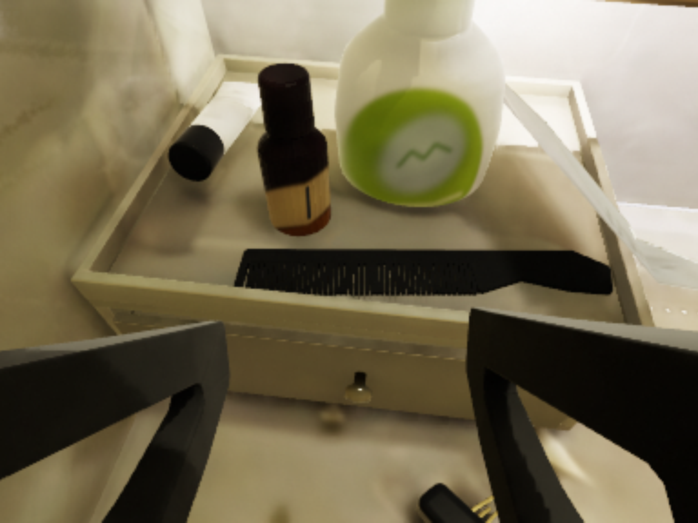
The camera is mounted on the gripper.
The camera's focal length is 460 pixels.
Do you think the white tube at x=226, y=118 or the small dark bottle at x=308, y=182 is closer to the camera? The small dark bottle
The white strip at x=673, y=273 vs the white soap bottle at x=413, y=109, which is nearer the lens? The white strip
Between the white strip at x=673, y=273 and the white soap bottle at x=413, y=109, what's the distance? Approximately 12.4 centimeters
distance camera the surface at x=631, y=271 Approximately 20.8 centimeters
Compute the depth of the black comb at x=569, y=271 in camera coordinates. Approximately 21.8 centimeters
